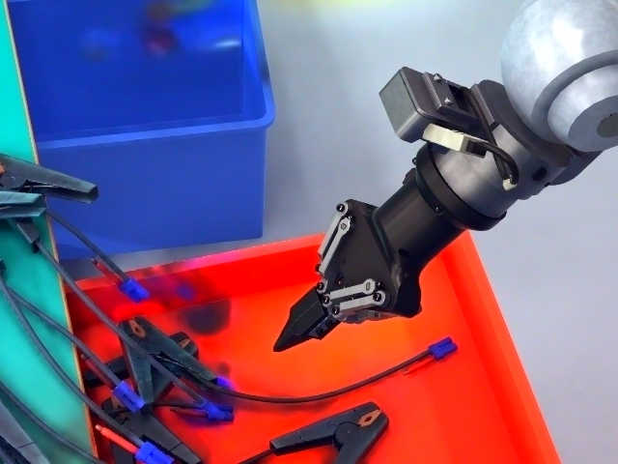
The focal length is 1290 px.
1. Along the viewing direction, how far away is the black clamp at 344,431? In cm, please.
133
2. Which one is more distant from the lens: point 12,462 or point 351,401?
point 351,401
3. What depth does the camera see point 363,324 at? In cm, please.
143
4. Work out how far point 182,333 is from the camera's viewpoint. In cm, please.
140
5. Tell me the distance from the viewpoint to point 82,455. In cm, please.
107
